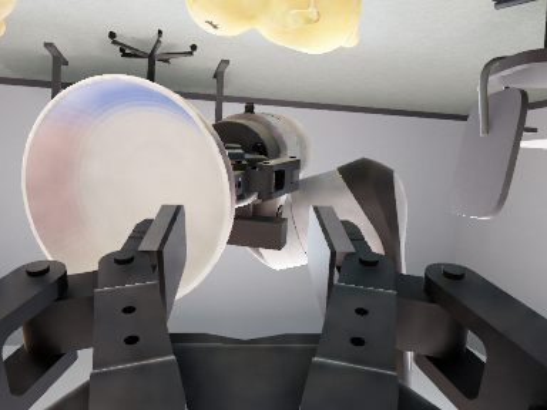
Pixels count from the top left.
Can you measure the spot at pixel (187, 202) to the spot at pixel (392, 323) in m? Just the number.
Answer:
0.209
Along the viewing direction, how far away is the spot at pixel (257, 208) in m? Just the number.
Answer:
0.456
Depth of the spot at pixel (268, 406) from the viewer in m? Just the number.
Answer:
0.071
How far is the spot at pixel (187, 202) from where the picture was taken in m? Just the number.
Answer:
0.277
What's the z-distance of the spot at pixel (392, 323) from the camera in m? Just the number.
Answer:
0.082
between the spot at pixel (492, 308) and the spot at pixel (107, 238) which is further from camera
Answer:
spot at pixel (107, 238)
